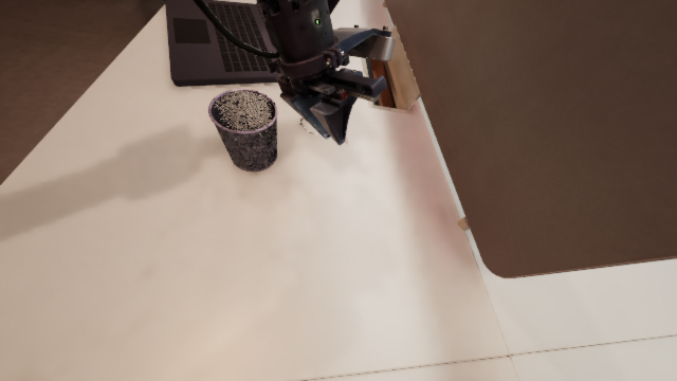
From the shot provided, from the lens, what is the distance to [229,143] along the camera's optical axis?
289 millimetres

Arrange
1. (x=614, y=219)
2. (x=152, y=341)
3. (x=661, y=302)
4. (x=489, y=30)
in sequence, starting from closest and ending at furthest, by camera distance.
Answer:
(x=614, y=219) → (x=152, y=341) → (x=489, y=30) → (x=661, y=302)

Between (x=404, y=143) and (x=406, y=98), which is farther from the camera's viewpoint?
(x=406, y=98)

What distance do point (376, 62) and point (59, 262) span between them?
93.0 cm

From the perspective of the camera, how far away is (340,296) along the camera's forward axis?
0.283m

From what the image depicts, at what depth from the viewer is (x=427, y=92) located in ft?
1.688

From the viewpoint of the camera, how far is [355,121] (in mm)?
471

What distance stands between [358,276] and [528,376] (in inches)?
10.83

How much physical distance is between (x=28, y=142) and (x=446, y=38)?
1899mm

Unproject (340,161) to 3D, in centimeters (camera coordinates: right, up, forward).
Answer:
(0.3, 5.8, 40.2)

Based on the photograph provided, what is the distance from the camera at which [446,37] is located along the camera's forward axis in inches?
18.06

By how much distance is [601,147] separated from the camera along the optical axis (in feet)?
0.695

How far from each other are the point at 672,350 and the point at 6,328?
0.946 m

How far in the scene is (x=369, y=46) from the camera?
231mm

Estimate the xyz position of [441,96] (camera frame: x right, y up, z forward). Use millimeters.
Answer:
(238, 216, 462)

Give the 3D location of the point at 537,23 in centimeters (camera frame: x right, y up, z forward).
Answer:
(27.7, 23.2, 27.9)

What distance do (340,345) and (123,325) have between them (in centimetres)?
24.9

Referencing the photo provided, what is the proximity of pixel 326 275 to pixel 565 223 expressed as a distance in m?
0.303

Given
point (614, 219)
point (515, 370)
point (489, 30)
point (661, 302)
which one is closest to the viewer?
point (614, 219)

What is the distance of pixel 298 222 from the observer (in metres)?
0.323

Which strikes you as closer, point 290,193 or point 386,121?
point 290,193

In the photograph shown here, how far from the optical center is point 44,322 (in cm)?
21.2
